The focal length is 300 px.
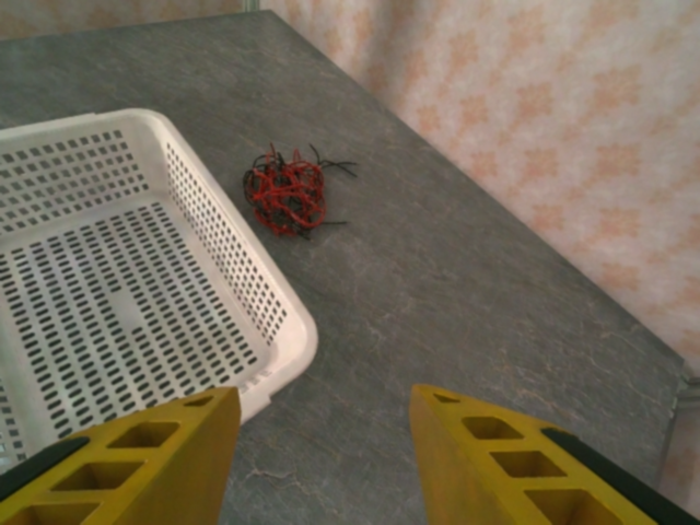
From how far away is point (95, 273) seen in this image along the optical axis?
33.4cm

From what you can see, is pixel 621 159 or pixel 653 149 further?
pixel 621 159

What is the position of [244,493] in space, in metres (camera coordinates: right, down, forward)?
(-0.097, 0.212, 0.274)

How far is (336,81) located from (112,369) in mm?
638

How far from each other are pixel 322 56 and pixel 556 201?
57.8 centimetres

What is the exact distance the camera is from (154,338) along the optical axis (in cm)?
31.5

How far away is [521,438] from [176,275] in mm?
379

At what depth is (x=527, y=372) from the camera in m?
0.400

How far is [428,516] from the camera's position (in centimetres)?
7.5

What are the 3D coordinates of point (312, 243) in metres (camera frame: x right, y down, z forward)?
(-0.054, -0.027, 0.425)

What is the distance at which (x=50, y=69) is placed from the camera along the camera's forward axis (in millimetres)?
478

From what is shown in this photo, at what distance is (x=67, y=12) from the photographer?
56.9cm

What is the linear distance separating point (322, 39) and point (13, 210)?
2.109 ft

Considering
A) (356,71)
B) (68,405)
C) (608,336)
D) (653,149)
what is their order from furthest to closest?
1. (356,71)
2. (608,336)
3. (653,149)
4. (68,405)

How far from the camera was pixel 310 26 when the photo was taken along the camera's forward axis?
0.680 meters

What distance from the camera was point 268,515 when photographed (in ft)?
0.887

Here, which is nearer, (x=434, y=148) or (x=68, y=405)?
(x=68, y=405)
